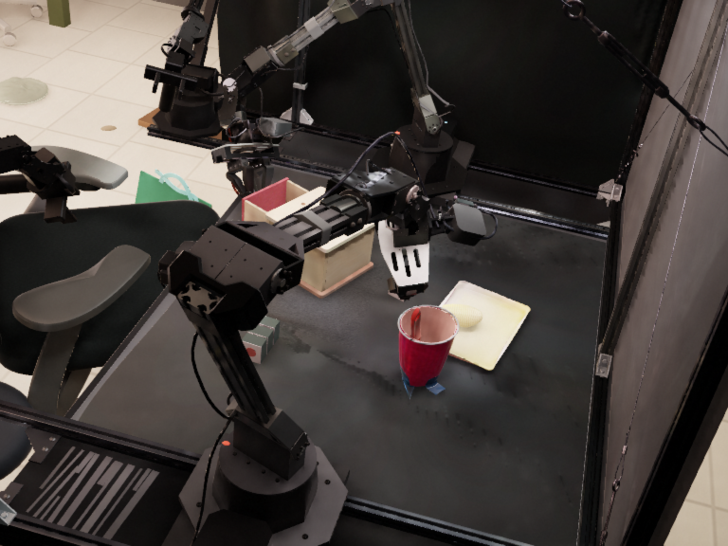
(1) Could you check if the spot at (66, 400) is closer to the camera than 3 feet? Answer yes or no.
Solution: no
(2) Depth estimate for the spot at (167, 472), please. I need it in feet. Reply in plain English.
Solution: The camera is 4.1 feet from the spot at (167, 472).
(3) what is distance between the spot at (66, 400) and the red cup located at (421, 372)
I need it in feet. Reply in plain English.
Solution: Around 2.6 feet.
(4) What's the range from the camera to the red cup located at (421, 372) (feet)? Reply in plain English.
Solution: It's 4.6 feet away.
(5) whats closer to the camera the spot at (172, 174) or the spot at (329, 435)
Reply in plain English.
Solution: The spot at (329, 435) is closer to the camera.
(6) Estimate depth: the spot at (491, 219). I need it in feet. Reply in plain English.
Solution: That's 6.1 feet.
